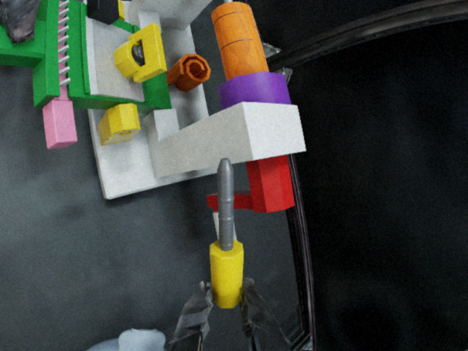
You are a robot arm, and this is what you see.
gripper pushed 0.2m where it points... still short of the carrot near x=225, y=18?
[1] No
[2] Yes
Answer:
[1] No
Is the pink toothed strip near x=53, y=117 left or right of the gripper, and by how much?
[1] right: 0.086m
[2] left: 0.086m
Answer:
[2] left: 0.086m
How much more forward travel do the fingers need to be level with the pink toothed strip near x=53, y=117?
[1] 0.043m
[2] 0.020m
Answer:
[1] 0.043m
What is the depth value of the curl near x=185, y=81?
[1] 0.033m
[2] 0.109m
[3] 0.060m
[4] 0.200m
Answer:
[4] 0.200m
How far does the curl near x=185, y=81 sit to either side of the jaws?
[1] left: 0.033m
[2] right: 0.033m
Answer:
[1] left: 0.033m
